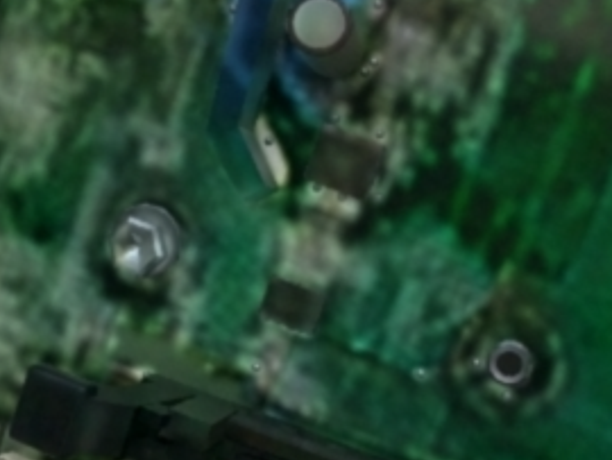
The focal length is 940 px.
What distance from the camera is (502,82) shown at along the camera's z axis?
94 millimetres

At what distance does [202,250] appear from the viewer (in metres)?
0.099

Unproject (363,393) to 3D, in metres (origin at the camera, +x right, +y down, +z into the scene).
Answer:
(0.006, 0.017, 0.096)

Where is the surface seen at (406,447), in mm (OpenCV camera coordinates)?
(10, 22, 95)

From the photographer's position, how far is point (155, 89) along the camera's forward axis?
0.101 m

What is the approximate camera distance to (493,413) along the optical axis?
3.67 inches

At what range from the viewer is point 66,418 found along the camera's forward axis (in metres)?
0.082

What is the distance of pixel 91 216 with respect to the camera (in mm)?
102

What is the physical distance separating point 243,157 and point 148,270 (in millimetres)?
16

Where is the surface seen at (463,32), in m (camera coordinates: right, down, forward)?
(0.016, -0.019, 0.095)

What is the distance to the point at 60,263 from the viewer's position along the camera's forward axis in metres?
0.102

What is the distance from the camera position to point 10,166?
0.103 m

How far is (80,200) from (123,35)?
0.69 inches

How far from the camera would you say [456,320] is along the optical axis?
0.094m
